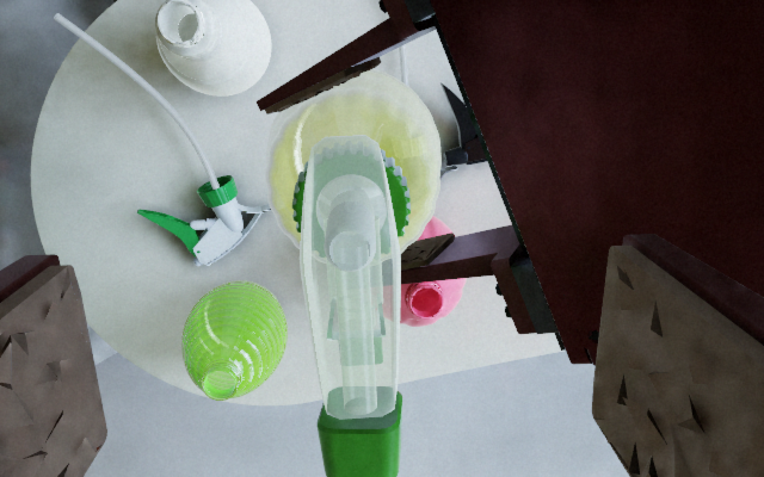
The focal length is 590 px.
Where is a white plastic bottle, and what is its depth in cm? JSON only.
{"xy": [229, 30], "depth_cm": 38.0}
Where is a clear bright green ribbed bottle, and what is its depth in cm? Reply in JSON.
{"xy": [234, 353], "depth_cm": 42.8}
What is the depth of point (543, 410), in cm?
104.6
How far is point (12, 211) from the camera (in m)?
0.599
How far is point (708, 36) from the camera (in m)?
0.121
